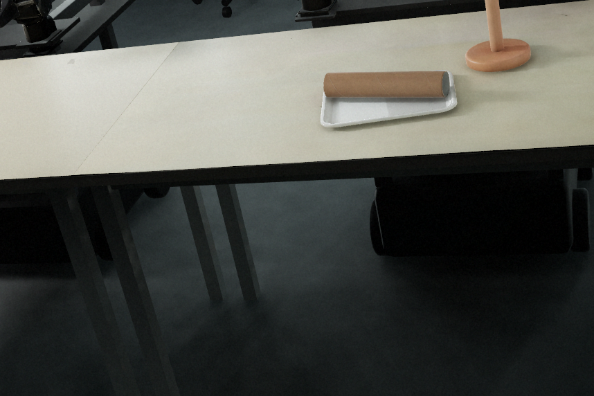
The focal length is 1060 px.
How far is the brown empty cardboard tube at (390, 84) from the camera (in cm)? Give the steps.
Physical span ≈ 24.9 cm
Endpoints: (323, 84), (449, 84)
Span in the image = 449 - 323 = 126 px
Depth = focal length * physical span / span in the image = 1060 * 24.9 / 126 = 209.5 cm
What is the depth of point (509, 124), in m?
1.898
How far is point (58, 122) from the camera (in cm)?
237.6
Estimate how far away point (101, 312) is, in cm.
233.2
